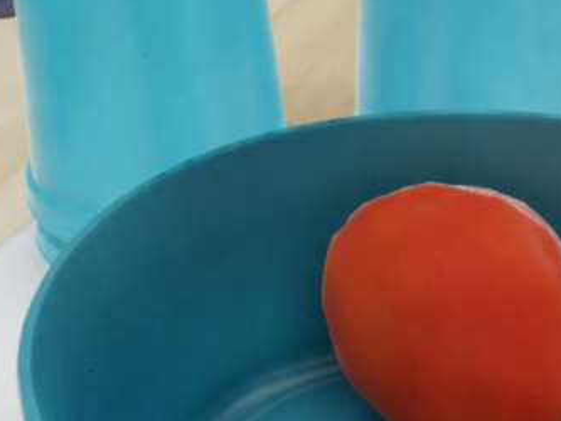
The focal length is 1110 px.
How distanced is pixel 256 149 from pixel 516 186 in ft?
0.157

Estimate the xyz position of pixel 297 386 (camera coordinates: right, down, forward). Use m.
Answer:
(0.003, 0.033, 0.210)

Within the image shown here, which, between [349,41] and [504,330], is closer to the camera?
[504,330]

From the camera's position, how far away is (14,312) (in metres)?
0.279

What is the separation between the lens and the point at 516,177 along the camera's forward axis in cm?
20.6

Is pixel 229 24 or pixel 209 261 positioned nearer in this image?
pixel 209 261

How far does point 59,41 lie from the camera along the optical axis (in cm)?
25.7

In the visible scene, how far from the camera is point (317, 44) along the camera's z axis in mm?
433

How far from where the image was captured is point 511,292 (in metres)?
0.161

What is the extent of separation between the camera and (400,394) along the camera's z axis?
170mm

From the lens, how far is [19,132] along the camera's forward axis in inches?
15.02

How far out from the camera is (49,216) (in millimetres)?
281

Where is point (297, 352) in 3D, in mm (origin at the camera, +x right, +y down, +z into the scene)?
(3, 27, 213)

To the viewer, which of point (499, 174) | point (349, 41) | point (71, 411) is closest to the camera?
point (71, 411)

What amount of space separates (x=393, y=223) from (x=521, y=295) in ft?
0.074

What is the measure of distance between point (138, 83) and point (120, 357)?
0.093 m

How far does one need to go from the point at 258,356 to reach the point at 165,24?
85 mm
